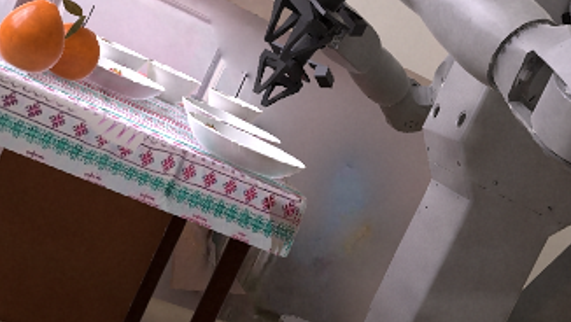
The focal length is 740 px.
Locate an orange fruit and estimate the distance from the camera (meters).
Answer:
[23, 46], 0.892 meters

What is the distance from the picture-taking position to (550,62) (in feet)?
2.372

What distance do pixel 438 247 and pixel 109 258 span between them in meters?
0.685

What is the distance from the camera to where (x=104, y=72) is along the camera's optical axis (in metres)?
1.079

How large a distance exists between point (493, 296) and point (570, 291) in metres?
0.168

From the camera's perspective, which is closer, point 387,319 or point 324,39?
point 324,39

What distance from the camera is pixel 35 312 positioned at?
4.952ft

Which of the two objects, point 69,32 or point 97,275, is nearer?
point 69,32

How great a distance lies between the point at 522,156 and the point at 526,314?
30.3 cm

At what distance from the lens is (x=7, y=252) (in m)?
1.468

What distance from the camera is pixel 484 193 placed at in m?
1.183

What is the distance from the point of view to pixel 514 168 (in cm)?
118.3

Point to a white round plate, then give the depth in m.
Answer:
(111, 83), 1.093 m

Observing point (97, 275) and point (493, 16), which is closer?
point (493, 16)

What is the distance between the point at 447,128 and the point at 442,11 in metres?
0.412

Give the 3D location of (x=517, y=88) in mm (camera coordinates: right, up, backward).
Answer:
(244, 76, -779)

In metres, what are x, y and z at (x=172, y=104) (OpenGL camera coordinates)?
(-0.206, 0.104, -1.353)

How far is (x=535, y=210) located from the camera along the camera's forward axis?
1201 millimetres

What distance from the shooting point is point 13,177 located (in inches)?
56.61

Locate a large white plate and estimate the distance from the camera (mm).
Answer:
[270,165], 953 mm
